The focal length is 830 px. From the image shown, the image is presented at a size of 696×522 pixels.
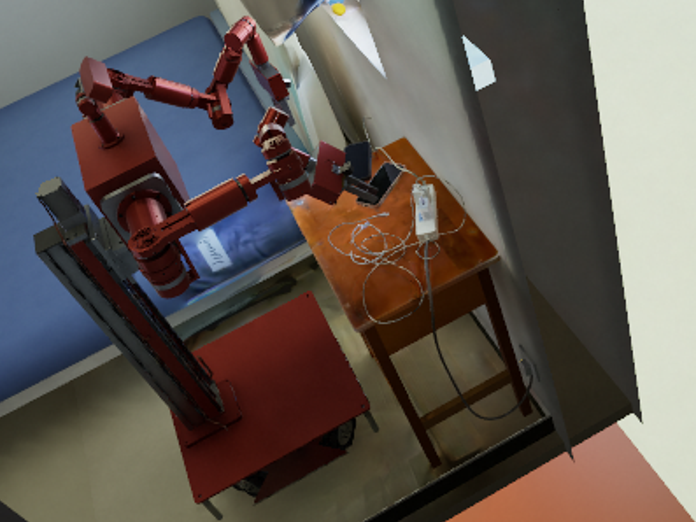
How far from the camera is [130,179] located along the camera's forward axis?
6.193ft

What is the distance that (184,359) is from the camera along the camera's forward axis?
2.460m

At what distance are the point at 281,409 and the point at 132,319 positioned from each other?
56.9 centimetres

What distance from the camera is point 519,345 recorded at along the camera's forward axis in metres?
2.335

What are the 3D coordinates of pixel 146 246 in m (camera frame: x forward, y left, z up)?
(1.695, 0.398, 0.030)

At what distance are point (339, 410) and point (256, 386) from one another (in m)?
0.313

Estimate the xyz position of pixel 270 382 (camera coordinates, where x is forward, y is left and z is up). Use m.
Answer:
(2.641, 0.239, -0.380)

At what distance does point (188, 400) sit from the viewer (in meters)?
2.531

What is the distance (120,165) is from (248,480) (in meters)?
1.147

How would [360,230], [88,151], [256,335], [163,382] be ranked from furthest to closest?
[256,335] → [163,382] → [360,230] → [88,151]

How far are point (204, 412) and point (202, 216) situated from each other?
1.022 meters

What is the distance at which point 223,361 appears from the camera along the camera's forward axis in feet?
9.084

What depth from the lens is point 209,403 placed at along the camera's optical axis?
2512 millimetres

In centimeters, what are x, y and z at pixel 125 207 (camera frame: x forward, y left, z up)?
(187.1, 48.4, 11.7)

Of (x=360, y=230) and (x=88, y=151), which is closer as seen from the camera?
(x=88, y=151)

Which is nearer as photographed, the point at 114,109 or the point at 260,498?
the point at 114,109

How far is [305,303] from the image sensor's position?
9.269 ft

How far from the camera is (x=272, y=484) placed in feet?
8.363

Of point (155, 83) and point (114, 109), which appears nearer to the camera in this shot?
point (114, 109)

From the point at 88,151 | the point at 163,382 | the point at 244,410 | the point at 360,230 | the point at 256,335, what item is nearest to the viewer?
the point at 88,151

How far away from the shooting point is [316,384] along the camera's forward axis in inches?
101.41

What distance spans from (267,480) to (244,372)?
352 mm

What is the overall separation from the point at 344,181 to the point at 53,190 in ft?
2.205
